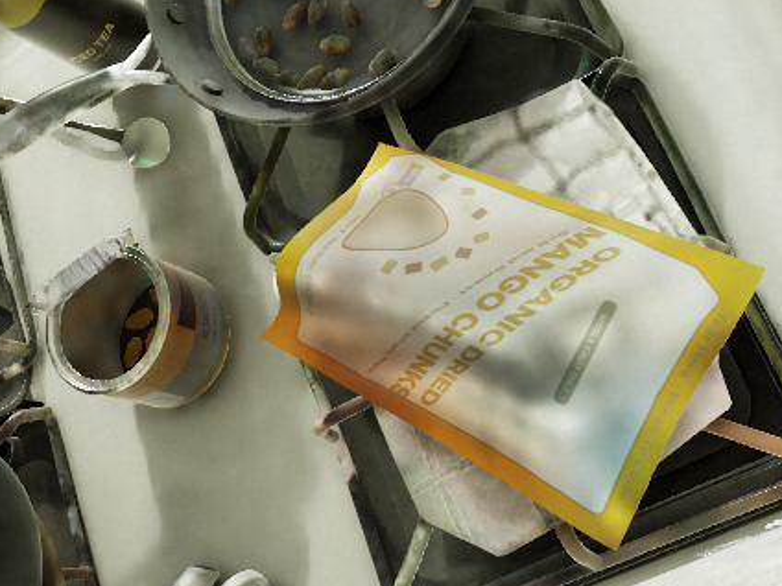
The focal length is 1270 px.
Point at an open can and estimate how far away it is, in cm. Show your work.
Pixel: (187, 325)
Edge pixels: (53, 276), (212, 383)
Span in pixels = sqrt((212 - 53)^2 + (383 - 276)^2) = 192 px
Actual span ≈ 10.8 cm
Depth = focal length * actual span / span in pixels = 1270 * 10.8 / 192 = 71.4 cm
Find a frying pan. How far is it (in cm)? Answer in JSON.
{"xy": [174, 34], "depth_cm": 71.4}
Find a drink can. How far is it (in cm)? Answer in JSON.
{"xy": [93, 37], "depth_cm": 75.3}
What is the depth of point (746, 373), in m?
0.586
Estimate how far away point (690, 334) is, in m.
0.514
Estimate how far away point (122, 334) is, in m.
0.770
